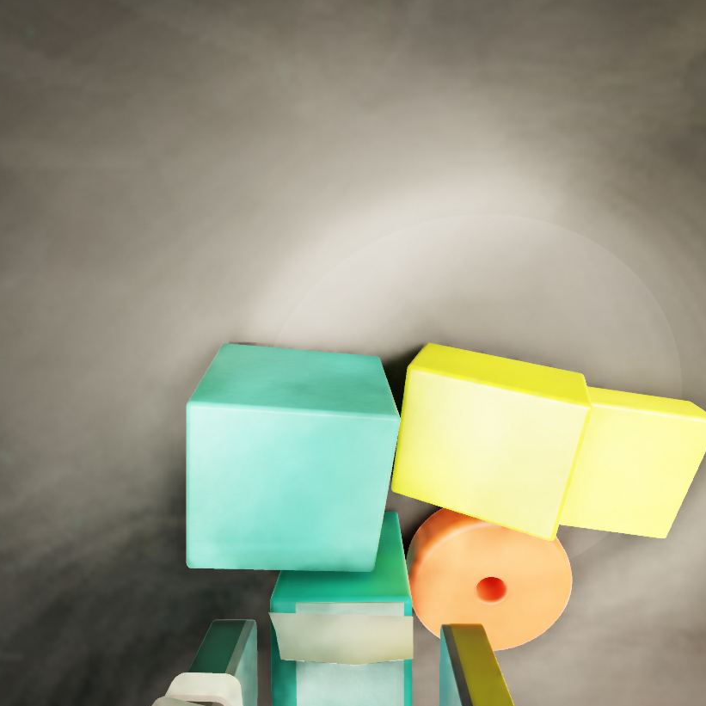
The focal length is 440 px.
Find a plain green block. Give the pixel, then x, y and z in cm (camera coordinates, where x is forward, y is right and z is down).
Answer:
(303, 500), at (7.1, -0.8, 2.3)

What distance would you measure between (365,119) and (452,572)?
3.59 inches

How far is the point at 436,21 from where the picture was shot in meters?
0.055

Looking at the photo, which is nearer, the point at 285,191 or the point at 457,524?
the point at 285,191

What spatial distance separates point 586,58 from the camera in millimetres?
60

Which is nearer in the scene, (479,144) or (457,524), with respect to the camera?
(479,144)

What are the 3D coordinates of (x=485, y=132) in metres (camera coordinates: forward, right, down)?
(0.072, 0.022, -0.037)

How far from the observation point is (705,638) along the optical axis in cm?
9.7

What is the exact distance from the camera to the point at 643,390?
9.2cm

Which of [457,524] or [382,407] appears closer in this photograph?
[382,407]

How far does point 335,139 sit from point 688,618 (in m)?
0.126

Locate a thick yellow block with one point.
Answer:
(522, 446)

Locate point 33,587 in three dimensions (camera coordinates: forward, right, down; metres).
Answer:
(0.074, -0.051, 0.038)

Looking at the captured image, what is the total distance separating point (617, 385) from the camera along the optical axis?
91 millimetres

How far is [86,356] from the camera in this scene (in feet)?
0.237

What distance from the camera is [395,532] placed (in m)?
0.093

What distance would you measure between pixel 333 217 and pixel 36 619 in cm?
8.3

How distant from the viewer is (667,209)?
7.7 centimetres
